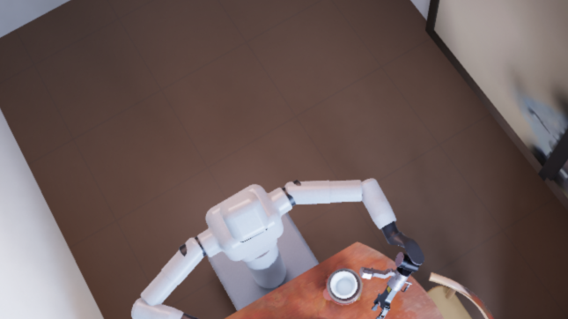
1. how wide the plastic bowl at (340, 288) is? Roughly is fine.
0.1 m
